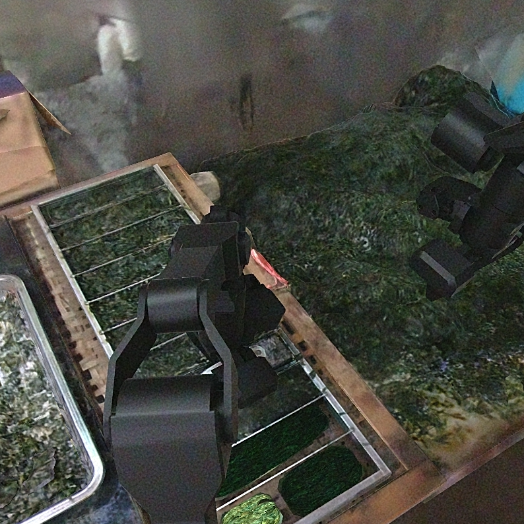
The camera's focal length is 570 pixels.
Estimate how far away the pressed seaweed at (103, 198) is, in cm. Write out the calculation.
Real size ≈ 22.0 cm
Endpoints: (44, 218), (160, 179)
Size in the image = √((160 - 44)² + (218 - 179)²) = 122 px
Depth = focal length × real size / size in the image = 570 × 22.0 / 122 = 102.8 cm
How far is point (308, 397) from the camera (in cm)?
79.2
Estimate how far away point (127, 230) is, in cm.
98.2
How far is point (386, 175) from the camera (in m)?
1.31
